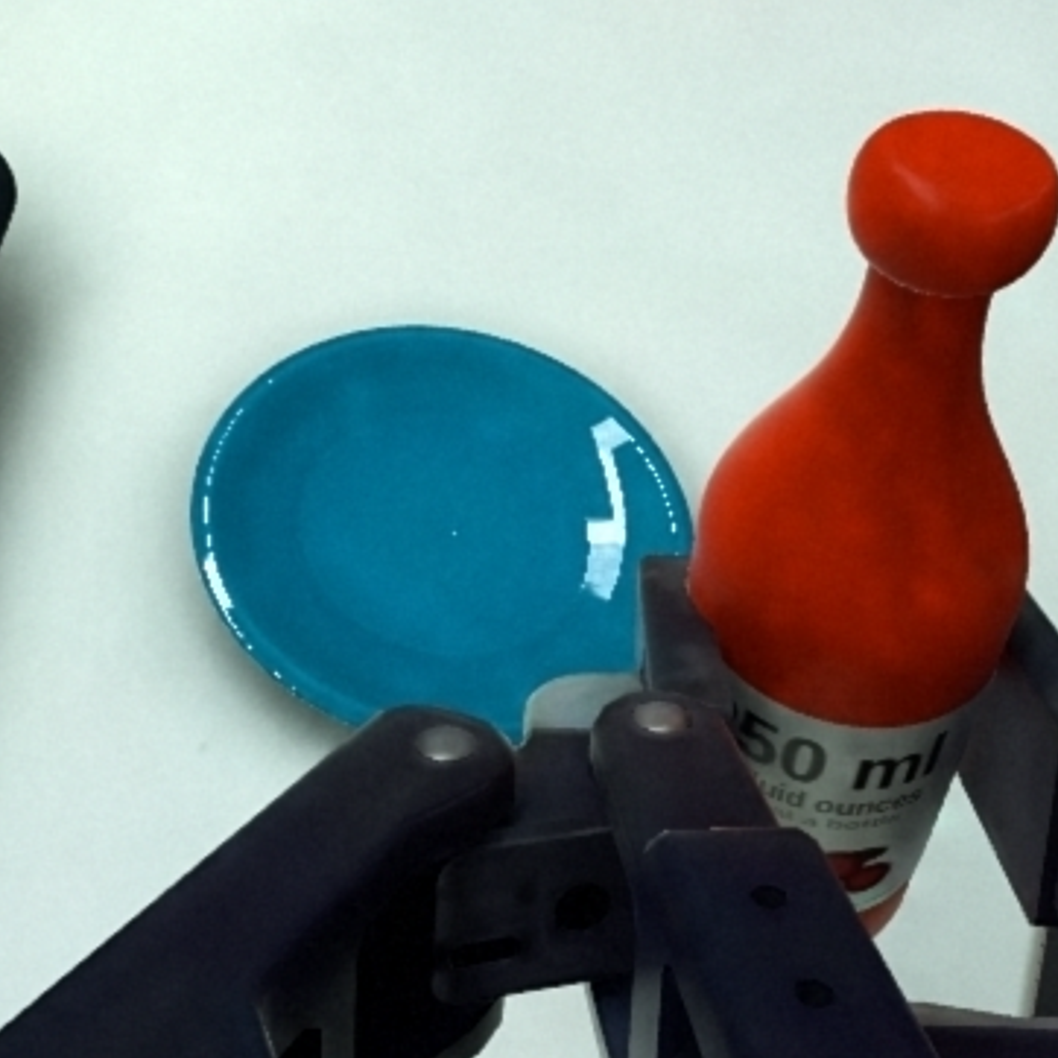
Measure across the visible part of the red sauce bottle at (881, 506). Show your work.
True span: about 3.1 cm
Edge pixels: (727, 445), (1028, 565)
Apparent span = sqrt((1028 - 727)^2 + (565 - 445)^2) = 324 px
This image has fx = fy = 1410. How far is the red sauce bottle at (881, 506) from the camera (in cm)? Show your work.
Depth = focal length * true span / apparent span = 1410 * 3.1 / 324 = 13.5 cm
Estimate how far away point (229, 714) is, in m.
0.250
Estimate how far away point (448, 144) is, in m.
0.383
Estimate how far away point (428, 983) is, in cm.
11.5
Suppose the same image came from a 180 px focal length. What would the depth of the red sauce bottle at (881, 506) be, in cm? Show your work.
Depth = focal length * true span / apparent span = 180 * 3.1 / 324 = 1.7 cm
